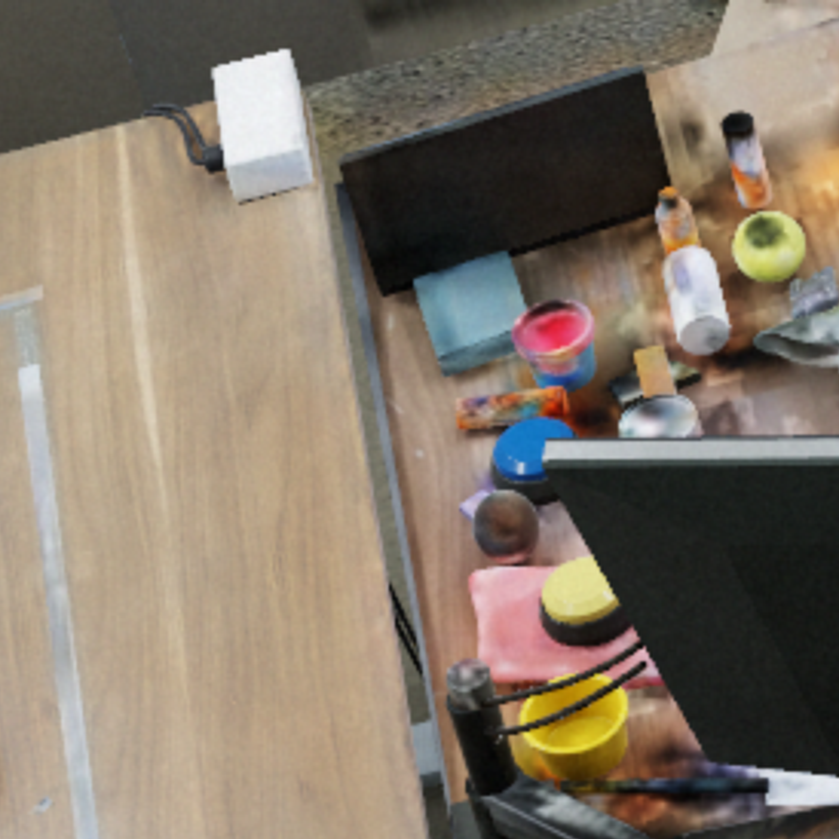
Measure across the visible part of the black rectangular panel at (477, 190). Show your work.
Actual size ≈ 26.6 cm
Edges: (358, 228), (658, 134)
Apparent size = sqrt((658 - 358)^2 + (228 - 134)^2) = 314 px
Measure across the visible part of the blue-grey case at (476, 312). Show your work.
Actual size ≈ 8.4 cm
Edges: (429, 328), (523, 298)
Apparent size = sqrt((523 - 429)^2 + (328 - 298)^2) = 99 px
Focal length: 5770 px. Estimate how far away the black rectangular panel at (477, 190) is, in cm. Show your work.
Distance from the camera = focal length * actual size / apparent size = 5770 * 26.6 / 314 = 488.8 cm
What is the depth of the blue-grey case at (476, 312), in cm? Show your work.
Distance from the camera = focal length * actual size / apparent size = 5770 * 8.4 / 99 = 489.6 cm
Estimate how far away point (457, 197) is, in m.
4.908
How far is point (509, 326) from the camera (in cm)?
490.0
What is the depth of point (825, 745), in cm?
429.3
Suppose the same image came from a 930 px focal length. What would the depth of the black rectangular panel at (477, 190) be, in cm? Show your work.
Distance from the camera = focal length * actual size / apparent size = 930 * 26.6 / 314 = 78.8 cm
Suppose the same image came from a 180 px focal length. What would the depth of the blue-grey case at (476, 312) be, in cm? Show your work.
Distance from the camera = focal length * actual size / apparent size = 180 * 8.4 / 99 = 15.3 cm
